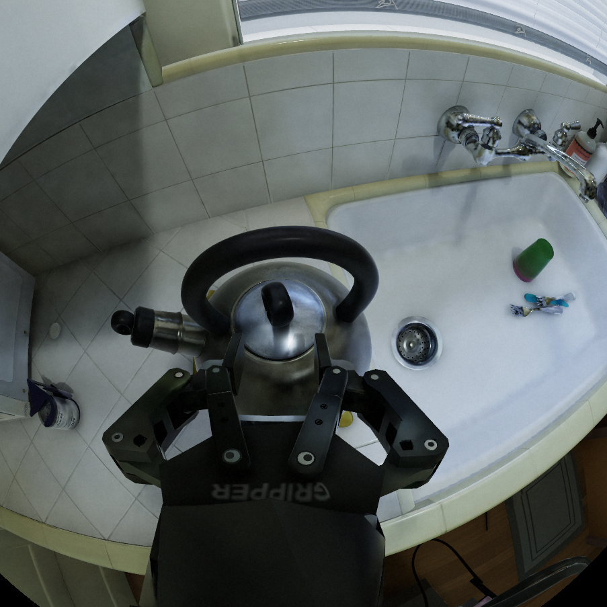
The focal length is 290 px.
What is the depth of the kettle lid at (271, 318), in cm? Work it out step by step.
Physical size ≈ 7.3 cm
Edge pixels: (235, 318), (323, 318)
Size in pixels = 323 − 235 = 88 px
Distance = focal length × physical size / size in pixels = 290 × 7.3 / 88 = 24.1 cm
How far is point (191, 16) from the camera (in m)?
0.21
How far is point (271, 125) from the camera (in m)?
0.36
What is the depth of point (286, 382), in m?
0.21
